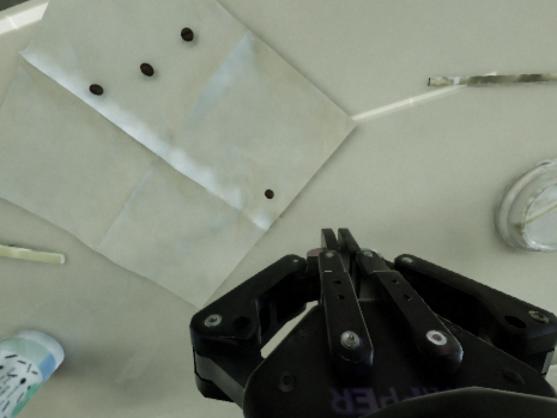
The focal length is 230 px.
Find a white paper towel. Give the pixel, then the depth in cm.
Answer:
[212,141], 20.3 cm

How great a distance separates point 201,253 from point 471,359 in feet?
0.741

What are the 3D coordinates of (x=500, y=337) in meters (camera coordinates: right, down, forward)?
(0.075, 0.042, 0.075)

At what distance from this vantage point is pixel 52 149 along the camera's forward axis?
216 millimetres

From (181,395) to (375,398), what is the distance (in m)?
0.366

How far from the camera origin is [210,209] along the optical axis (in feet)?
0.752

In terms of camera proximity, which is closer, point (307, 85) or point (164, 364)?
point (307, 85)

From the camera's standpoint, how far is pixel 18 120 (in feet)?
0.686

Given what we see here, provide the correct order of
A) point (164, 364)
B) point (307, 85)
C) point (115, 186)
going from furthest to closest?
1. point (164, 364)
2. point (115, 186)
3. point (307, 85)

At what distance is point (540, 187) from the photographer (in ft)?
0.590

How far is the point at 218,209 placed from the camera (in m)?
0.228

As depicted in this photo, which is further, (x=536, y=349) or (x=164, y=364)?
(x=164, y=364)

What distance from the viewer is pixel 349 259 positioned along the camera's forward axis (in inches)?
5.25

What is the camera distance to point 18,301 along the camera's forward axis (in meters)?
0.291

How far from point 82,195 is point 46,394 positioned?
0.290 m

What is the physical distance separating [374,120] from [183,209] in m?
0.190

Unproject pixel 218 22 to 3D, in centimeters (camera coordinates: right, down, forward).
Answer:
(-4.3, -14.1, 16.9)

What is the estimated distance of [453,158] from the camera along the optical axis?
0.196 m

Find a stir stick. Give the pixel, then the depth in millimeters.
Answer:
[454,79], 169 millimeters
